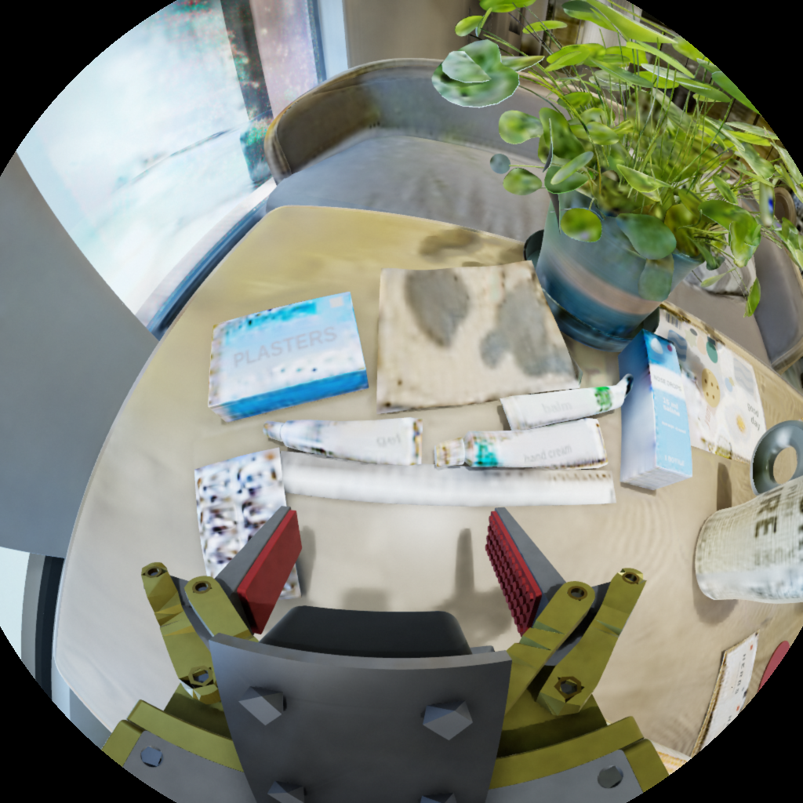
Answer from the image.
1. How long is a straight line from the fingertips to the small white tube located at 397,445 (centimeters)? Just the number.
5.9
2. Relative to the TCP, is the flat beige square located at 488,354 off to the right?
Yes.
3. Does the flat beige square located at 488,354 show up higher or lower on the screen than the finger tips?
Higher.
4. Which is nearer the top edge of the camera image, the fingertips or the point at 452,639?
The fingertips.
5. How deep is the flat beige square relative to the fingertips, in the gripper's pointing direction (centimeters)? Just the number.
8.6
